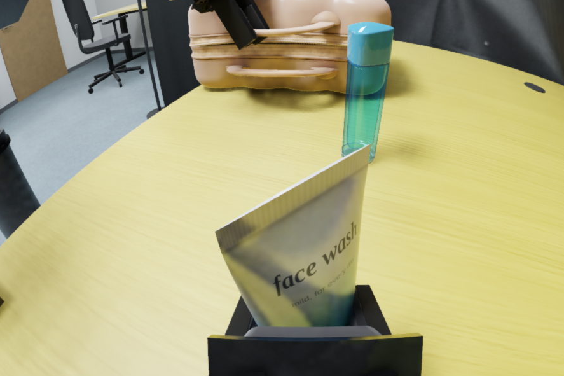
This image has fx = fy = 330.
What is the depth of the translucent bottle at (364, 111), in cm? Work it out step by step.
Real size ≈ 3.6 cm
Edges: (344, 109), (382, 113)
Size in the image = √((382 − 344)² + (113 − 109)²) = 38 px
Depth = focal length × real size ÷ size in the image = 330 × 3.6 ÷ 38 = 31.3 cm
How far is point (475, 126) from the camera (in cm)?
40.5
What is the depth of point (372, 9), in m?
0.361
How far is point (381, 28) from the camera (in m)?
0.236
